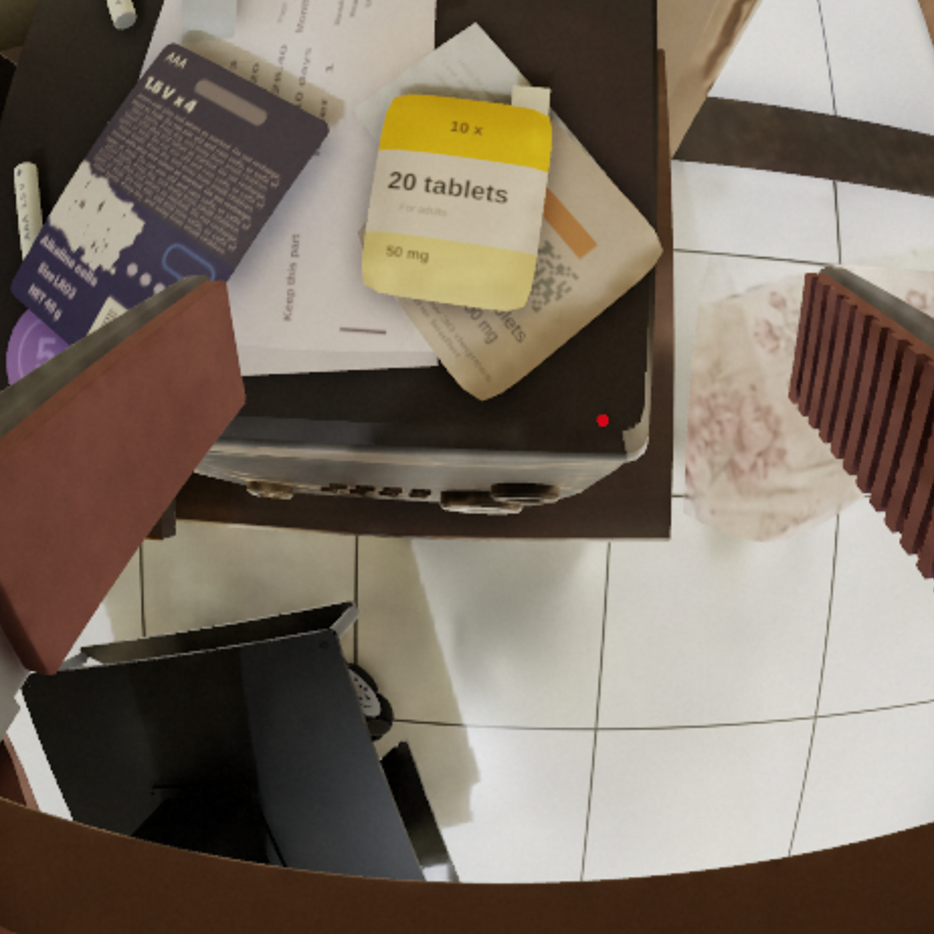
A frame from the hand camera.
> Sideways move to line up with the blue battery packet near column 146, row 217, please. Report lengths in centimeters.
left: 13.1
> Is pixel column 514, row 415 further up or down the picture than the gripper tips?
Down.
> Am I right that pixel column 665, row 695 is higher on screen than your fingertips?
No.
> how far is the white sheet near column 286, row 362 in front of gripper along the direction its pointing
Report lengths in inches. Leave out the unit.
4.1
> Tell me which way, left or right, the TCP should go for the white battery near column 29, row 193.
left
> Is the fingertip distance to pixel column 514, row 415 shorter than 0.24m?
Yes.
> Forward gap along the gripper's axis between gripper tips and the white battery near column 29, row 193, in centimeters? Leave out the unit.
13.0
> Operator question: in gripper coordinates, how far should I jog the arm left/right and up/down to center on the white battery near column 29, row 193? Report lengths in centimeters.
left: 19.7; up: 1.3
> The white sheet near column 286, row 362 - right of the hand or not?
No.
